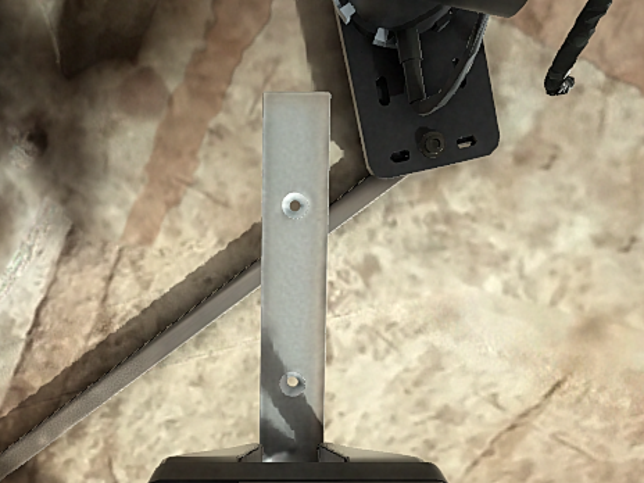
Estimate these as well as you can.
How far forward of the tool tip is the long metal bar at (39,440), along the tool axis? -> 113 millimeters.
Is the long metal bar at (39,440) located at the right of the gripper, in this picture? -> No.
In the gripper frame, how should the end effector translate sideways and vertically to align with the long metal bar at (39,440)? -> Left 151 millimeters; down 41 millimeters.
